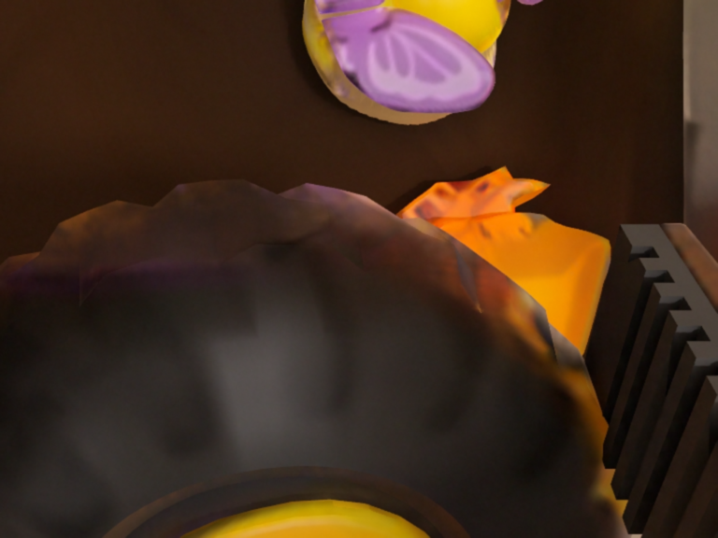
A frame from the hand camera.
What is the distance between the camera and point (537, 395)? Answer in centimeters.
roughly 7.3cm
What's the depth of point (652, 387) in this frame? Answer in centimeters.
roughly 6.4cm
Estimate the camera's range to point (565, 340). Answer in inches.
roughly 3.3in
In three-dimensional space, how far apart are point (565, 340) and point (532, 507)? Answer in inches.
roughly 0.8in
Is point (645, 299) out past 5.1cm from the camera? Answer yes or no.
yes
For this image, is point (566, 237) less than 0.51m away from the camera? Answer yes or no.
yes
